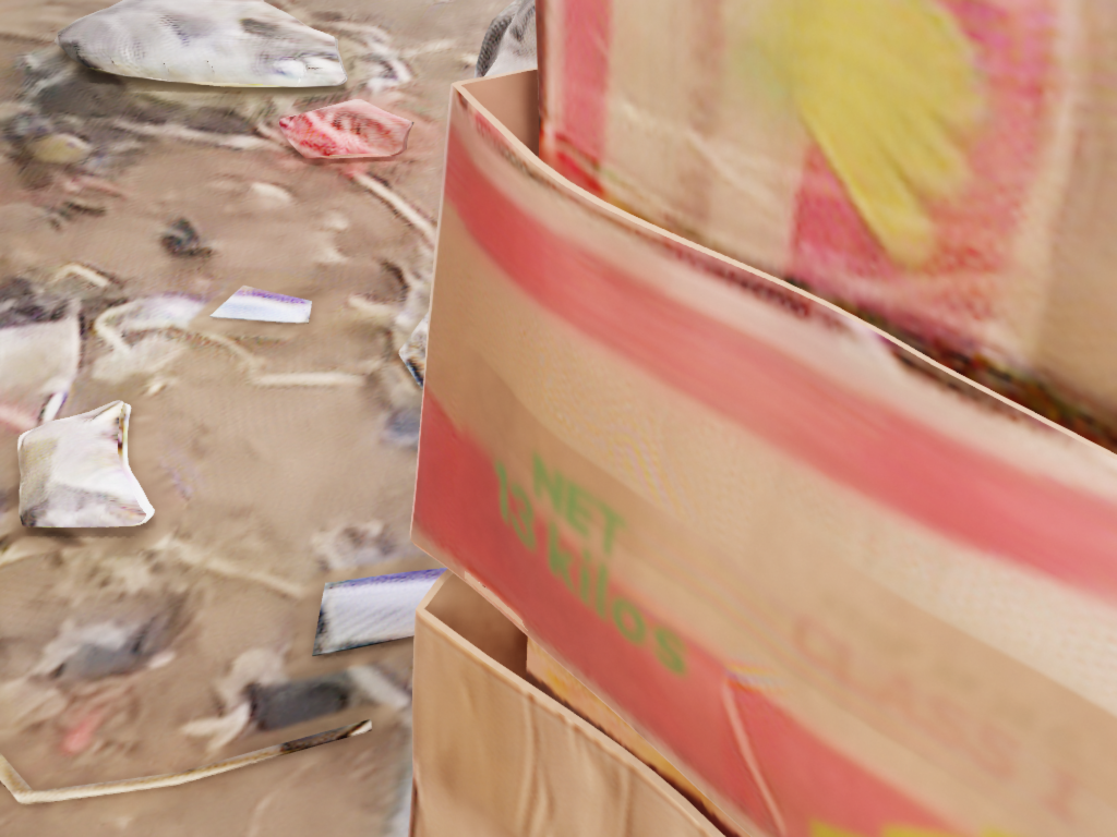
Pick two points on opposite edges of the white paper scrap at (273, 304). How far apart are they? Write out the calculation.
Real span ~ 9.0 cm
Edges: (225, 301), (310, 307)
Span in pixels = sqrt((310 - 225)**2 + (307 - 301)**2) = 85 px
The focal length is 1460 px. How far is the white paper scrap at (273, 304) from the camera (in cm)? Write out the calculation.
Distance = focal length * real span / span in pixels = 1460 * 9.0 / 85 = 154.6 cm
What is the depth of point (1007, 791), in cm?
53.1
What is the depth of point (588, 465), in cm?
63.0
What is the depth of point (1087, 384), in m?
0.513
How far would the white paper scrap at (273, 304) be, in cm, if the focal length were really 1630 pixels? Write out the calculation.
Distance = focal length * real span / span in pixels = 1630 * 9.0 / 85 = 172.6 cm
